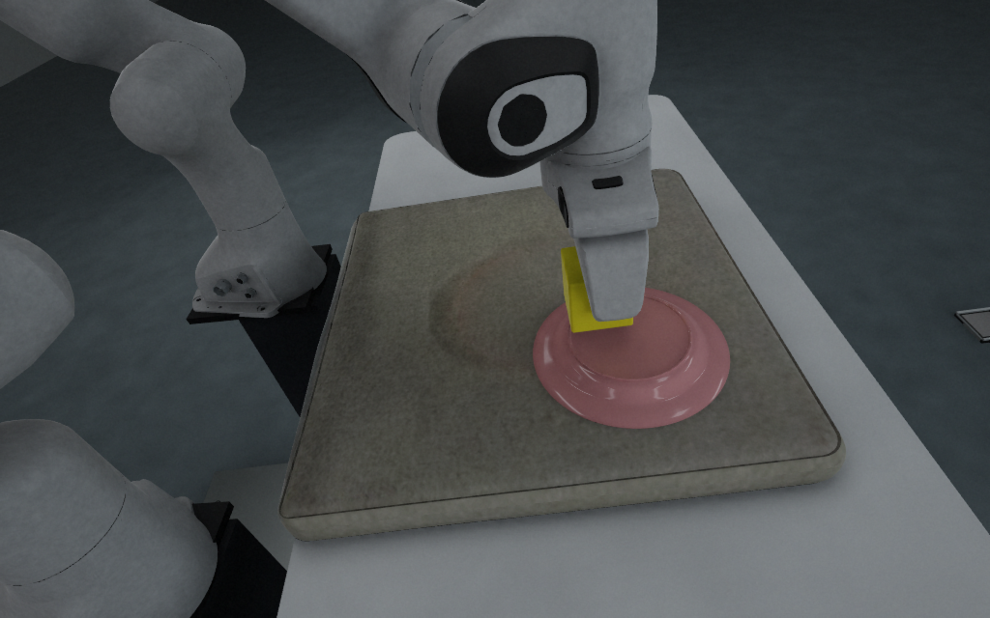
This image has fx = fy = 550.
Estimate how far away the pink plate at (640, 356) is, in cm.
55.9
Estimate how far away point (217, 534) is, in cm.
60.2
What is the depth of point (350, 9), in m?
0.37
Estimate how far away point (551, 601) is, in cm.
45.5
